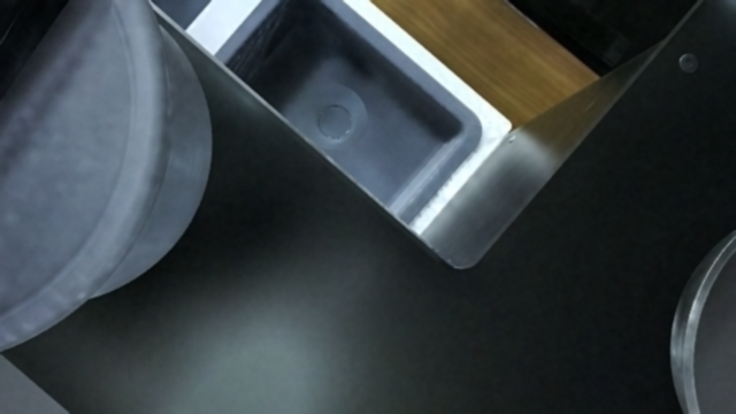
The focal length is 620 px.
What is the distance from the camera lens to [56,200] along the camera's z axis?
0.147m

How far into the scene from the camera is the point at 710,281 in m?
0.212

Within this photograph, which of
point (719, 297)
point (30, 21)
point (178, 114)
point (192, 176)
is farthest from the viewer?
point (719, 297)

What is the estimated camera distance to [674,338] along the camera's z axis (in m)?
0.229

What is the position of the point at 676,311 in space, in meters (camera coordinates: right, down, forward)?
(0.116, 0.039, 0.232)

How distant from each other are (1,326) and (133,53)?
73mm

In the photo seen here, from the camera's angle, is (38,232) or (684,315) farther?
(684,315)

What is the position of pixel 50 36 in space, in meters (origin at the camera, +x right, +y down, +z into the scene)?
(-0.076, -0.041, 0.147)

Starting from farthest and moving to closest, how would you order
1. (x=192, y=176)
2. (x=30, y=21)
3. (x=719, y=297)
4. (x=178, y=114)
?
(x=719, y=297) > (x=192, y=176) > (x=178, y=114) > (x=30, y=21)

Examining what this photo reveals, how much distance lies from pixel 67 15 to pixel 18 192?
44mm

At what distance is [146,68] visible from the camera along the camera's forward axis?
0.151 meters

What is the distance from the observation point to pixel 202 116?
21.6 centimetres

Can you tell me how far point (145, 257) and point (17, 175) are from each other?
6.5cm

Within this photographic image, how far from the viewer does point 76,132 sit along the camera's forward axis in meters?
0.147

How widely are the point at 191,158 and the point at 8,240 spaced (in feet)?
0.220

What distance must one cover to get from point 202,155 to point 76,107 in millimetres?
70

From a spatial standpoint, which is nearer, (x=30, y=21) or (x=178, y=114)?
(x=30, y=21)

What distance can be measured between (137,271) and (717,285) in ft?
0.709

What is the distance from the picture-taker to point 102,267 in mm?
150

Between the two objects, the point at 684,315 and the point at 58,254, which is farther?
the point at 684,315

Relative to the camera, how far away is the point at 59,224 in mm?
148

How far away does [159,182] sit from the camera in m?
0.155

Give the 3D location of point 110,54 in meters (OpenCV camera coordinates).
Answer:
(-0.063, -0.037, 0.150)
